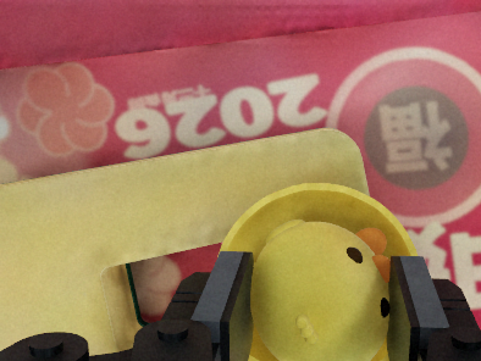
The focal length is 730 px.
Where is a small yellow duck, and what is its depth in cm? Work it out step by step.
Location: (329, 311)
Endpoints: (250, 292), (390, 307)
Size in pixels = sqrt((390 - 250)**2 + (307 - 292)**2) = 141 px
Physical size ~ 3.0 cm
Distance from the camera = focal length * physical size / size in pixels = 730 * 3.0 / 141 = 15.5 cm
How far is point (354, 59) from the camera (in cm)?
20.5
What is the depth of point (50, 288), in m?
0.18
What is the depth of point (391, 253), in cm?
17.7
